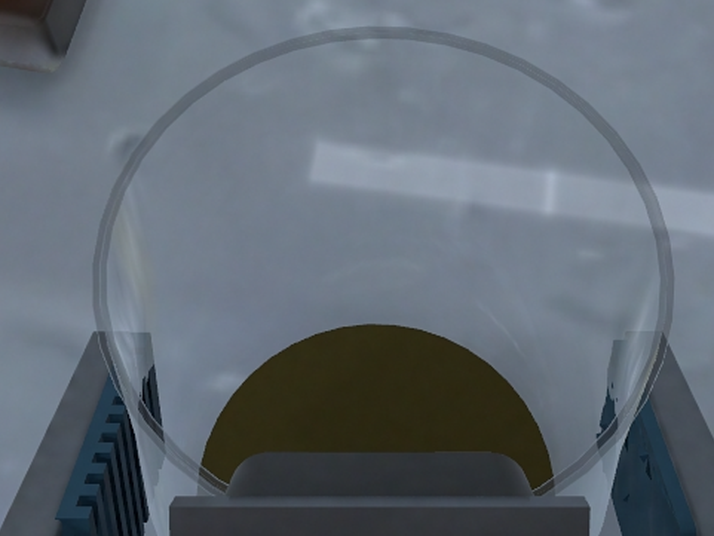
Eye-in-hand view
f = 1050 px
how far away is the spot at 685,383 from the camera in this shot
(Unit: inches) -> 5.9 in
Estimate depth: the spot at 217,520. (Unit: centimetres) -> 6.8 cm
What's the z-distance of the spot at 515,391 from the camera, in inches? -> 8.0 in
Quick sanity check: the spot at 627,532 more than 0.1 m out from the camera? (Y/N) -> Y
